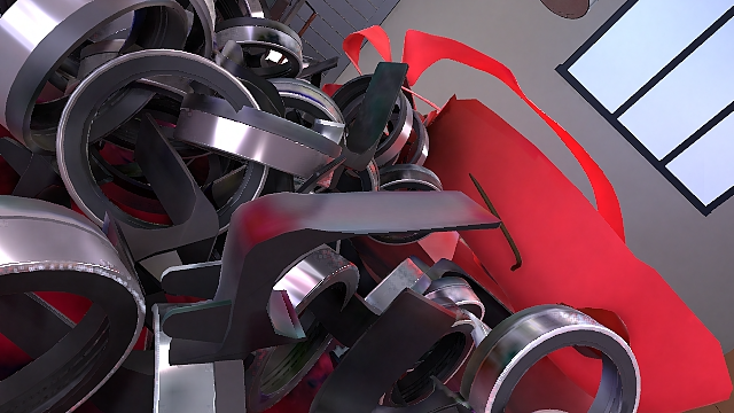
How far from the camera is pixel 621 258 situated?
34.9cm

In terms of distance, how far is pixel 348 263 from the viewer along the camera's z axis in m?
0.19

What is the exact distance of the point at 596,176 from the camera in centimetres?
42.3

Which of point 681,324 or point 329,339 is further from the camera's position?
point 681,324

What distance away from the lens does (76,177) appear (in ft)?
0.50

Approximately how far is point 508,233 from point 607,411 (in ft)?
0.66

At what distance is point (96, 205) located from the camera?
15.9cm

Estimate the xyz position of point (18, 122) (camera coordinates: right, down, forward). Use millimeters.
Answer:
(-106, -26, 141)

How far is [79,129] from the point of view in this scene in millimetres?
151

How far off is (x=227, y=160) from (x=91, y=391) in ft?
0.49

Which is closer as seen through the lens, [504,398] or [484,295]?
[504,398]

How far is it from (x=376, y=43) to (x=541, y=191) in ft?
0.75

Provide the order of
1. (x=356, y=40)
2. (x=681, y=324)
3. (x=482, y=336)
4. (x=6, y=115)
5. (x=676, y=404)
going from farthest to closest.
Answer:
(x=356, y=40) > (x=676, y=404) > (x=681, y=324) > (x=482, y=336) > (x=6, y=115)

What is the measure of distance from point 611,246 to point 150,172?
0.32 m

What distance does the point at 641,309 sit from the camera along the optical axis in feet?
1.21

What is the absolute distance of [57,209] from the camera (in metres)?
0.10

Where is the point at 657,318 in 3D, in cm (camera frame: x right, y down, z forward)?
(22.9, 8.8, 36.4)

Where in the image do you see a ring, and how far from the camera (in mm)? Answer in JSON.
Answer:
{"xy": [543, 337], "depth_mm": 170}
